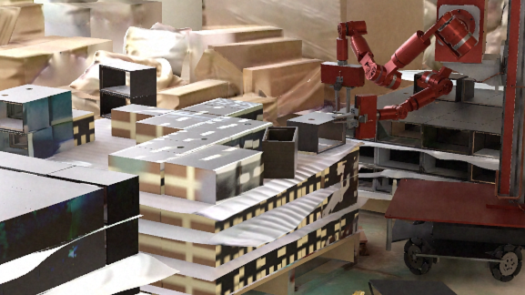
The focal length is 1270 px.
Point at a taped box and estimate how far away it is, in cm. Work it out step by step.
Position in the image: (84, 127)
Edge pixels: (82, 110), (84, 143)
Apparent span = √((84 − 82)² + (143 − 110)²) = 33 px
Actual span ≈ 12.9 cm
Depth = focal length × actual span / apparent span = 1270 × 12.9 / 33 = 496.5 cm
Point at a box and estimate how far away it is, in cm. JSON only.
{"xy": [146, 81], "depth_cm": 509.9}
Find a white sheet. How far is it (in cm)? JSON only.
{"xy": [234, 263], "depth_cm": 411.9}
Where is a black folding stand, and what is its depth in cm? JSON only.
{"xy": [411, 289], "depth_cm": 399.8}
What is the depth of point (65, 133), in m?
4.647
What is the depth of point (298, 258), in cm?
450.5
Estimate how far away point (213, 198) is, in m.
3.988
